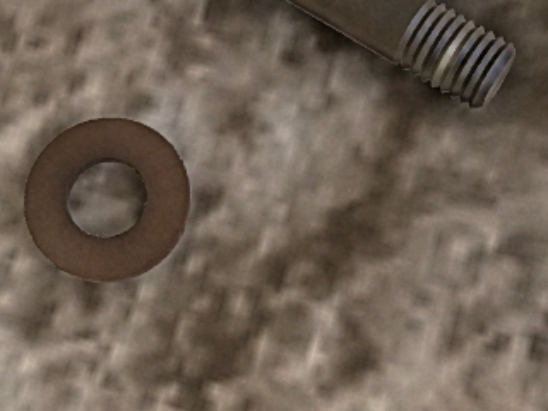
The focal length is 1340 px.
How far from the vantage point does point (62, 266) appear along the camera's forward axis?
0.18 m

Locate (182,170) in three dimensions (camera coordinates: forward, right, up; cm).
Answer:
(18.2, -1.2, 0.5)

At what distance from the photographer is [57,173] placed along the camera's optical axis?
0.18 meters

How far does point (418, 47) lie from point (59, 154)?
5.1 centimetres

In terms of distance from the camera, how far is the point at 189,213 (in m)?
0.18

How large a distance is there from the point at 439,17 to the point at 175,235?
0.148 feet

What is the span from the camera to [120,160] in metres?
0.18

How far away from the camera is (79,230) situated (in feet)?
0.59

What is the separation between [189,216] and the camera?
0.18 metres

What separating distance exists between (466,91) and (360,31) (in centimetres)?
1.6

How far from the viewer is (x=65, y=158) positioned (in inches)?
7.22

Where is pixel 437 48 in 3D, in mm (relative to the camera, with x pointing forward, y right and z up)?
(176, 21, 20)

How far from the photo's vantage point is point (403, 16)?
0.582ft

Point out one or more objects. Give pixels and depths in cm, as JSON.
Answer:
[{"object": "brown washer", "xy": [122, 261], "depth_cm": 17.9}, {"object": "stud bolt", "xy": [430, 43], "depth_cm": 17.7}]
